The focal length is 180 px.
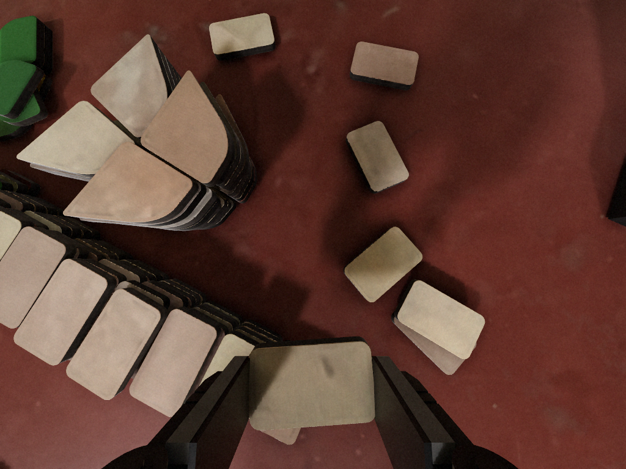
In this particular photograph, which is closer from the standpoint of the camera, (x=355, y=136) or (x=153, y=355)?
(x=153, y=355)

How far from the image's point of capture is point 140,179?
0.280 feet

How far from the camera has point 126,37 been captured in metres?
0.15

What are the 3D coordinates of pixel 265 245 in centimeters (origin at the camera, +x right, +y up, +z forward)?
(-3.3, -0.7, 12.7)

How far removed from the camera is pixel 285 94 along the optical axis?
14.0 cm

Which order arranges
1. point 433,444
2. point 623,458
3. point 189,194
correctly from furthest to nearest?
point 623,458 → point 189,194 → point 433,444

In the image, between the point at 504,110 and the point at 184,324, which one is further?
the point at 504,110

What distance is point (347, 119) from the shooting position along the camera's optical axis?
0.14m

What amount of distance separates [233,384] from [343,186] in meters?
0.12

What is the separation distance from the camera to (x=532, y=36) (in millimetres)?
144

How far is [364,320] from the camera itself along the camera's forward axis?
0.397 feet

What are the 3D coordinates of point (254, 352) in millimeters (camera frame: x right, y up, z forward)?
(-23, -46, 71)

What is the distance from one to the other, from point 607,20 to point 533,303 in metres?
0.23

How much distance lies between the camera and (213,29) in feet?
0.46

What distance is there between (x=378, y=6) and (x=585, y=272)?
0.821 ft

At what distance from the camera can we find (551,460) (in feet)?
0.36

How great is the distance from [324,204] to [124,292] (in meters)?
0.12

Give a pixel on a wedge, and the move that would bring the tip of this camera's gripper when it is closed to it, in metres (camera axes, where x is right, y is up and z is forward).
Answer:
(118, 93), offset (-0.101, 0.133, 0.026)
